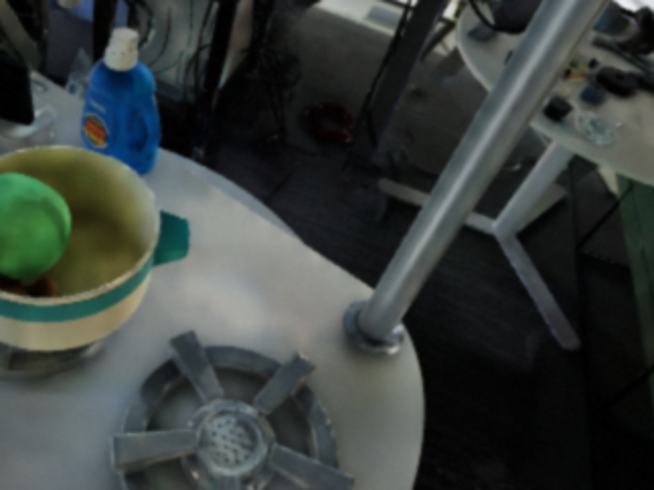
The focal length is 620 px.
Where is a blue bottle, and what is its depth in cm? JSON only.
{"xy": [118, 96], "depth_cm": 45.5}
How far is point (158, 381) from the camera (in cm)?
38.1
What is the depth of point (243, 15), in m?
2.17
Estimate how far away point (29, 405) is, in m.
0.37
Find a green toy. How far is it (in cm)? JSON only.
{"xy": [13, 205], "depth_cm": 35.9}
